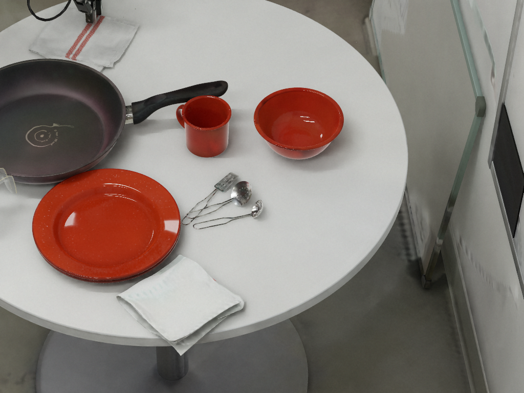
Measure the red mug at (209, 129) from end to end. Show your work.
True span ≈ 11.5 cm
Edge pixels: (197, 96), (218, 155)
Span in the image = √((218 − 197)² + (155 − 96)²) = 63 px
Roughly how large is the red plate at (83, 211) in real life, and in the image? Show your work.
True span ≈ 25.8 cm
Edge pixels: (32, 224), (180, 224)
Span in the image = 180 − 32 = 148 px
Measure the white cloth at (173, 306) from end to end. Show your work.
True span ≈ 14.4 cm
Edge pixels: (145, 328), (211, 277)
Span in the image = √((211 − 145)² + (328 − 277)²) = 83 px
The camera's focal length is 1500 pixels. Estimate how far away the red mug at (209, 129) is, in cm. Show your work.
Depth = focal length × true span / span in the image = 1500 × 11.5 / 63 = 273.8 cm
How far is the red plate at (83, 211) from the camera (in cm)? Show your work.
Depth = focal length × true span / span in the image = 1500 × 25.8 / 148 = 261.5 cm
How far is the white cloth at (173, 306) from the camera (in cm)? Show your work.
Depth = focal length × true span / span in the image = 1500 × 14.4 / 83 = 260.2 cm
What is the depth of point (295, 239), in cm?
264.6
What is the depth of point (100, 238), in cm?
261.9
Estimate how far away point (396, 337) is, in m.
3.42
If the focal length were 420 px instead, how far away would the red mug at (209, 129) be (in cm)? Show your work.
Depth = focal length × true span / span in the image = 420 × 11.5 / 63 = 76.7 cm
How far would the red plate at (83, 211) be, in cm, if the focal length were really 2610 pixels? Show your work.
Depth = focal length × true span / span in the image = 2610 × 25.8 / 148 = 455.0 cm
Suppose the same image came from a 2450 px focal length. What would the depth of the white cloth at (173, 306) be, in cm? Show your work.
Depth = focal length × true span / span in the image = 2450 × 14.4 / 83 = 425.1 cm
